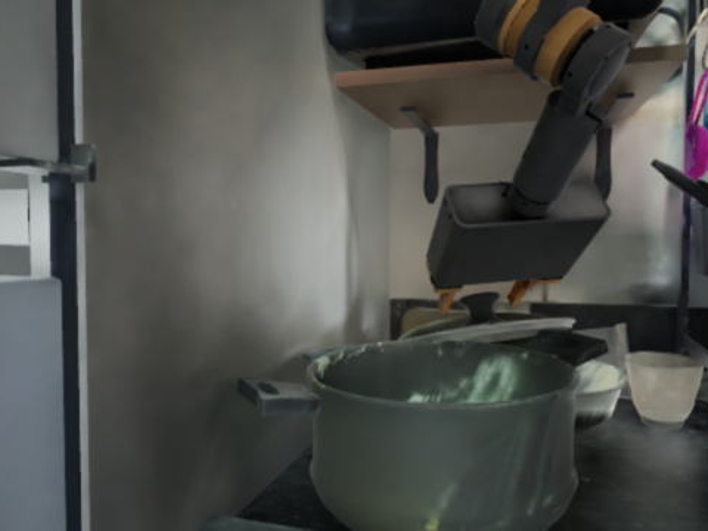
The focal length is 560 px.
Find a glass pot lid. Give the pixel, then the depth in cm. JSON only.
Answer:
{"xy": [497, 329], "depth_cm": 49.7}

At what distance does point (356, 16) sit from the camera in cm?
53.7

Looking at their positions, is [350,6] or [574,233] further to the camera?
[350,6]

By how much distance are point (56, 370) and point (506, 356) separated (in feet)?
1.176

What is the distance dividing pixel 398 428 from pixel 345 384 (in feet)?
0.512

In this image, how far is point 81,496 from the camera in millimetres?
277

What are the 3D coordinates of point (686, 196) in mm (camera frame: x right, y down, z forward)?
(413, -85, 677)

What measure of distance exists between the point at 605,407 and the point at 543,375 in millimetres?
138

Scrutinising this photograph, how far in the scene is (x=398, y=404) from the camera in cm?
32.9

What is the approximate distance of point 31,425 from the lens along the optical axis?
24.2cm

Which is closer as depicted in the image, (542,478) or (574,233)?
(542,478)

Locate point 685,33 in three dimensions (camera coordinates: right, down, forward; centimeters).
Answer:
(41.2, -28.9, 67.9)

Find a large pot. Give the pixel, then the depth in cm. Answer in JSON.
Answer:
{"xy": [419, 427], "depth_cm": 32.9}

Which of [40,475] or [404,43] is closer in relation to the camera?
[40,475]

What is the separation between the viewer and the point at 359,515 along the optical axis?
34.9 cm

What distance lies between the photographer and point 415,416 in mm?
329

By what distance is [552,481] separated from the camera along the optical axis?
0.349 meters

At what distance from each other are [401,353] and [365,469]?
0.590ft

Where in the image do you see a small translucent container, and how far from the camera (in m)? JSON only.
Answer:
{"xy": [665, 384], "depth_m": 0.557}

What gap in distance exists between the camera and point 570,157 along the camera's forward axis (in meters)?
0.403
